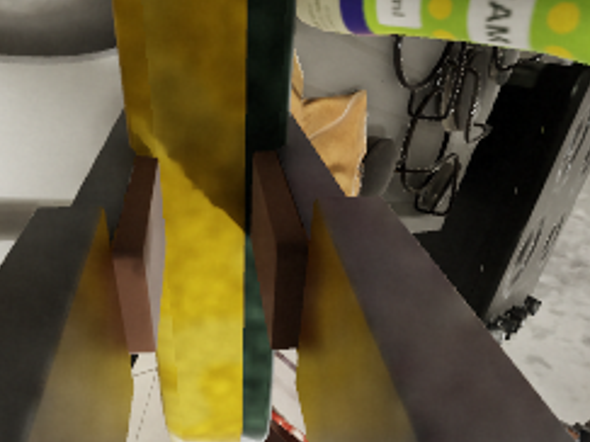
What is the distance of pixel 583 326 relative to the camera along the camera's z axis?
55.09 inches

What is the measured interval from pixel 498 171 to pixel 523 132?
0.240 ft

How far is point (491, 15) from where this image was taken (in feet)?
0.789

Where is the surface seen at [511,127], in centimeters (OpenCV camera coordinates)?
(34.5, -17.3, 83.2)

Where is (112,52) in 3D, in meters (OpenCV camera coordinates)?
(-0.099, -0.093, 0.210)

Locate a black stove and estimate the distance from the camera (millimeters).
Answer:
[525, 222], 826 millimeters

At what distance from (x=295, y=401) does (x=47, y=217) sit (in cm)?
202.8

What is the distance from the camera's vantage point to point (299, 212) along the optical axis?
0.154 ft

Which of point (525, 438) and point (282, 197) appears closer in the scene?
point (525, 438)

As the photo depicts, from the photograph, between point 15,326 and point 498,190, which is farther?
point 498,190

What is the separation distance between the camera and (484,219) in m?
0.866

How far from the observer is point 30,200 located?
209 millimetres

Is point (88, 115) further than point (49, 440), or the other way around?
point (88, 115)

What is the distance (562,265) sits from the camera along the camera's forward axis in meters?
1.407

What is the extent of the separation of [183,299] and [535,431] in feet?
0.179

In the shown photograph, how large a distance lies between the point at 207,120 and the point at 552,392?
5.290 feet

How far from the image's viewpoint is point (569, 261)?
139.8 centimetres

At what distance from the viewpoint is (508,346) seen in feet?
4.916
